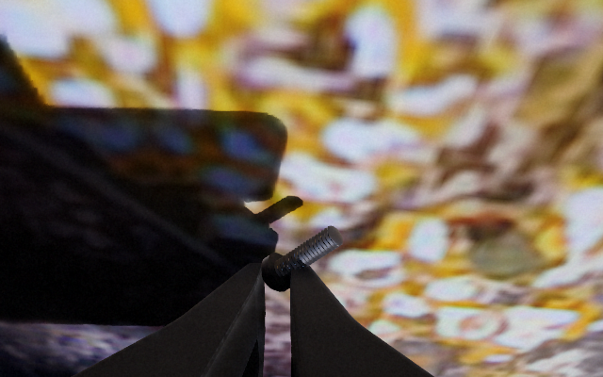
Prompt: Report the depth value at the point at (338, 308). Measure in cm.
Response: About 6.4cm.

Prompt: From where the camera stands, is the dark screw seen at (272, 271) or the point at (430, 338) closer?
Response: The dark screw seen at (272, 271).

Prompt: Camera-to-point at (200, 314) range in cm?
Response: About 6.2cm.

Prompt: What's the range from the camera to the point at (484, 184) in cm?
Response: About 8.9cm.

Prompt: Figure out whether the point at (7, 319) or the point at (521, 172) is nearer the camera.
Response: The point at (521, 172).

